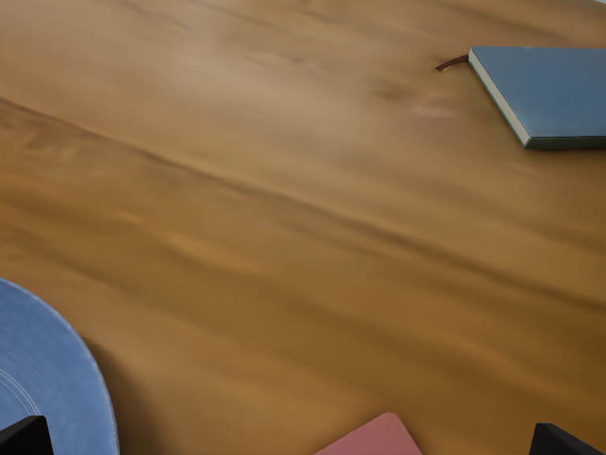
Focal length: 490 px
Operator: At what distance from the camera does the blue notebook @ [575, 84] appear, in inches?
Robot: Approx. 19.4 inches
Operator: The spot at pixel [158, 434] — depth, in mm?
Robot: Approx. 251 millimetres
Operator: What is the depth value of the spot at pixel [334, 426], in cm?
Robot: Approx. 26.4 centimetres
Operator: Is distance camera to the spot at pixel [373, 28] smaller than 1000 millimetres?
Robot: Yes
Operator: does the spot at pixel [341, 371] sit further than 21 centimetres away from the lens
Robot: Yes
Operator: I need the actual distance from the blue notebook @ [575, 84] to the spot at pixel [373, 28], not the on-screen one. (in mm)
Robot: Approx. 217 millimetres
